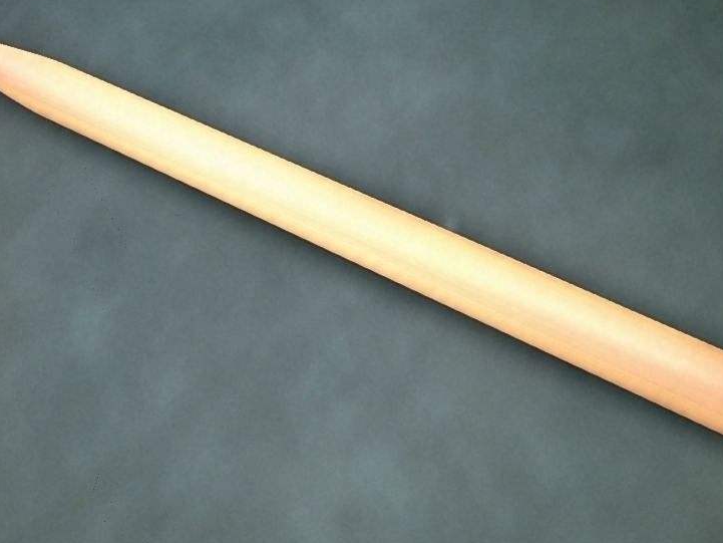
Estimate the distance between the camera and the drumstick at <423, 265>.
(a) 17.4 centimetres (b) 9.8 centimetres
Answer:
(a) 17.4 centimetres
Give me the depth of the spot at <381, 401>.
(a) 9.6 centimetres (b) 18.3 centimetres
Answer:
(b) 18.3 centimetres
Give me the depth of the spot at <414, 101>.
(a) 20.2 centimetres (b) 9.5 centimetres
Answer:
(a) 20.2 centimetres
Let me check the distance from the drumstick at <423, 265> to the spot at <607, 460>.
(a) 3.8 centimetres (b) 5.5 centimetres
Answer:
(b) 5.5 centimetres
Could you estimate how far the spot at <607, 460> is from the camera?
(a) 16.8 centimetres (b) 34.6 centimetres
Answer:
(a) 16.8 centimetres
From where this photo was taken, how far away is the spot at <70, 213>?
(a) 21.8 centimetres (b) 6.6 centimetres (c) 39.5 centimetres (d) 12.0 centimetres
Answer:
(a) 21.8 centimetres
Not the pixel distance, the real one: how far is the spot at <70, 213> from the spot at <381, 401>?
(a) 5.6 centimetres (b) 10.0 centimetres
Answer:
(b) 10.0 centimetres
